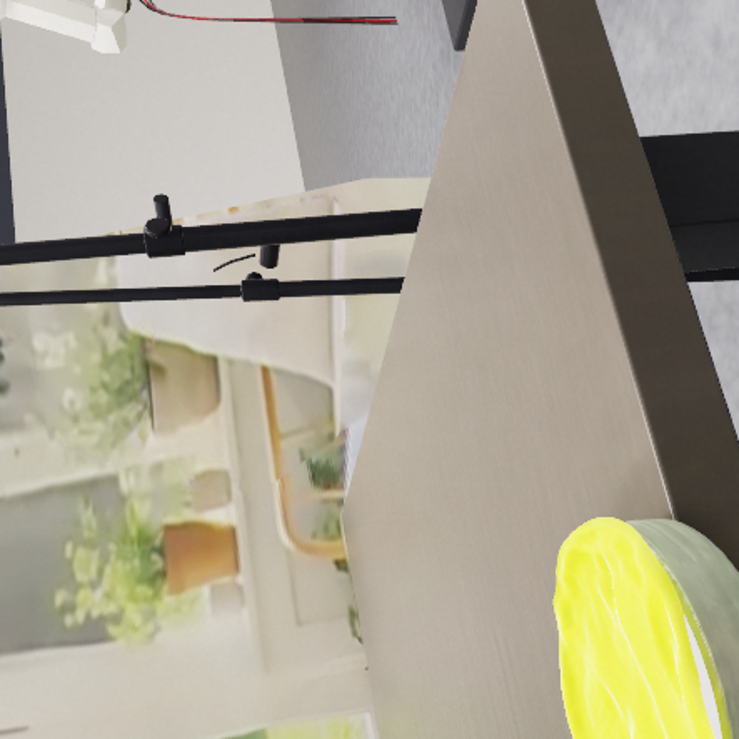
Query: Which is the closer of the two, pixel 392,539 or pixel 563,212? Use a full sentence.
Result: Comparing pixel 392,539 and pixel 563,212, the smaller distance from the camera belongs to pixel 563,212.
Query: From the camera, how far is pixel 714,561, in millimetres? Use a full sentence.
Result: The depth of pixel 714,561 is 190 mm.
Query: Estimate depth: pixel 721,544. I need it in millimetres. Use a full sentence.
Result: Pixel 721,544 is at a depth of 214 mm.
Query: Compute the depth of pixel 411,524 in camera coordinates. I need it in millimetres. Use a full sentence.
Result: Pixel 411,524 sits 568 mm from the camera.
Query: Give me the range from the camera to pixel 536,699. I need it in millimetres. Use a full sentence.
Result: In this image, the depth of pixel 536,699 is roughly 343 mm.
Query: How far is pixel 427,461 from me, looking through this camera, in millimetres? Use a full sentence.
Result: The z-distance from the camera to pixel 427,461 is 496 mm.
